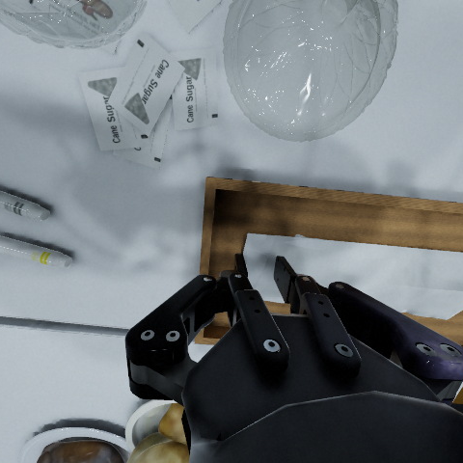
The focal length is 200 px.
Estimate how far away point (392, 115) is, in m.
0.163
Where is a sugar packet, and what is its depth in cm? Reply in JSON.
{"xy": [189, 99], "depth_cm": 15.7}
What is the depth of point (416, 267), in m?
0.184
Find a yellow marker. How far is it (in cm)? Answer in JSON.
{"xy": [8, 248], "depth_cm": 17.9}
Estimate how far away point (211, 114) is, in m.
0.161
